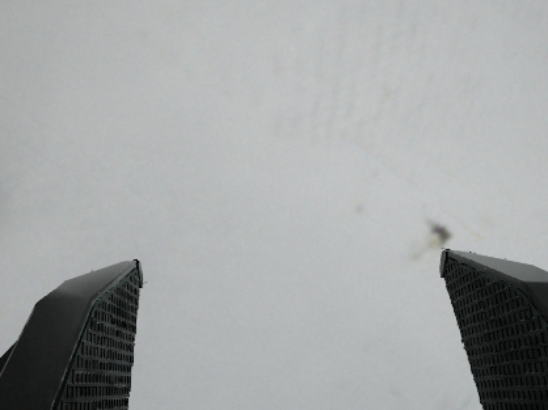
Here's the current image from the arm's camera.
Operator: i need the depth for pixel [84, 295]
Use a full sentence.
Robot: Looking through the camera, pixel [84, 295] is about 3.0in away.
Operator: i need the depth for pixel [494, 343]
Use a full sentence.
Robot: Looking through the camera, pixel [494, 343] is about 3.3in away.
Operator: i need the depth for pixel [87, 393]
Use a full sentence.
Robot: Looking through the camera, pixel [87, 393] is about 2.7in away.
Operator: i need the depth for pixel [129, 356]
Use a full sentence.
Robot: Looking through the camera, pixel [129, 356] is about 3.6in away.
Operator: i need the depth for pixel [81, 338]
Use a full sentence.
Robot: Looking through the camera, pixel [81, 338] is about 2.7in away.
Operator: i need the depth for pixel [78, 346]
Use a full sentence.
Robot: Looking through the camera, pixel [78, 346] is about 2.6in away.
